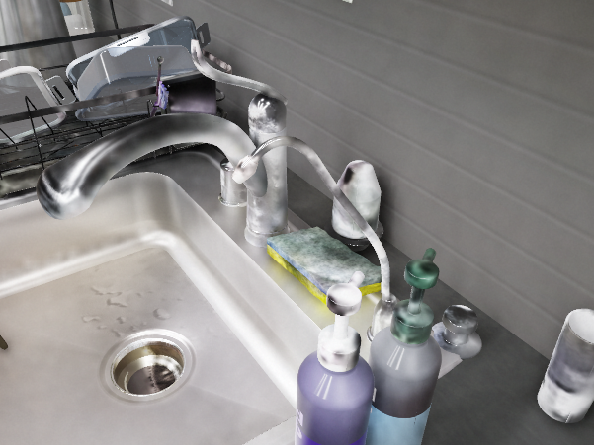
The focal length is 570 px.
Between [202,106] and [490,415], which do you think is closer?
[490,415]

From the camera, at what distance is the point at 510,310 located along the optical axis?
0.584 m

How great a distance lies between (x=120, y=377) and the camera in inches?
28.66

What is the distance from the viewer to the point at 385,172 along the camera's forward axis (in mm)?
678

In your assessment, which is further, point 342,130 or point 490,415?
point 342,130

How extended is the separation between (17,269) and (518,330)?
2.188 feet

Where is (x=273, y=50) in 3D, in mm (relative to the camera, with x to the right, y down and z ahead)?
(-33, -241, 798)

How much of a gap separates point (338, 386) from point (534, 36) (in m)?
0.326

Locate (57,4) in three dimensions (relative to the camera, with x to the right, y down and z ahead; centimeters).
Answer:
(-44.3, -40.5, 104.4)

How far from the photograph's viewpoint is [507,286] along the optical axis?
57.7cm

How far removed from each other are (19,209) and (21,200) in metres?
0.013

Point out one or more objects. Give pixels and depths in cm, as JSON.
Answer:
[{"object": "tap spout", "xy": [97, 165], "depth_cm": 47.9}, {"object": "cup", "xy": [577, 340], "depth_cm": 45.4}]

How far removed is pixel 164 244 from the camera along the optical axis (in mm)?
896

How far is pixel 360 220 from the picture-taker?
0.483 meters

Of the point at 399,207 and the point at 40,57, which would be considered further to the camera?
the point at 40,57

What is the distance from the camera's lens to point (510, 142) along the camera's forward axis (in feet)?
1.711

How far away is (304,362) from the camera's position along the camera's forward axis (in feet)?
1.219

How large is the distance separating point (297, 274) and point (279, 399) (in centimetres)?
14.9
